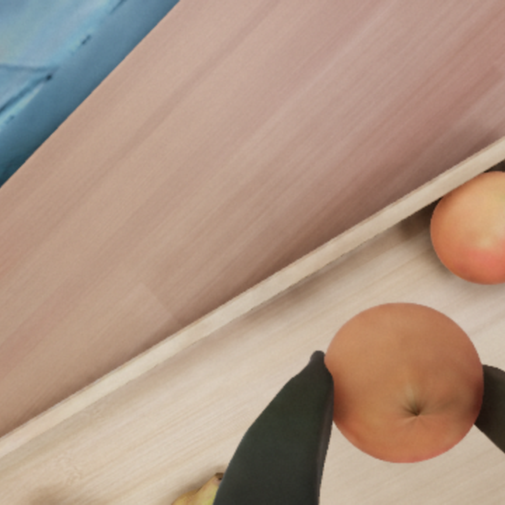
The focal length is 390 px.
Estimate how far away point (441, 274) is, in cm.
21.7
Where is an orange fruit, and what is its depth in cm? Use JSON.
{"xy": [431, 375], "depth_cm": 11.3}
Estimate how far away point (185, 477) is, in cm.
23.2
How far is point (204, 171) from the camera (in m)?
0.227
